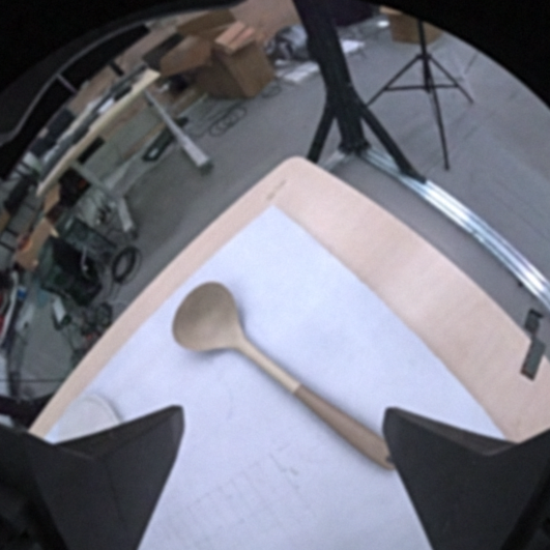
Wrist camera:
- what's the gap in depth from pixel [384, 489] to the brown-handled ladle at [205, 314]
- Around 0.147 metres
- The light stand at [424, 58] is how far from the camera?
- Around 0.891 metres
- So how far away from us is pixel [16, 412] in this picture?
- Around 0.962 metres
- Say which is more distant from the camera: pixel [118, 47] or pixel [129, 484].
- Pixel [118, 47]
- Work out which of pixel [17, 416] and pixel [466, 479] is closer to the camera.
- Pixel [466, 479]
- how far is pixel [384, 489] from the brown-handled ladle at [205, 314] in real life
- Around 0.290 metres
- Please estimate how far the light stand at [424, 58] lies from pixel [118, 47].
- Around 1.420 metres
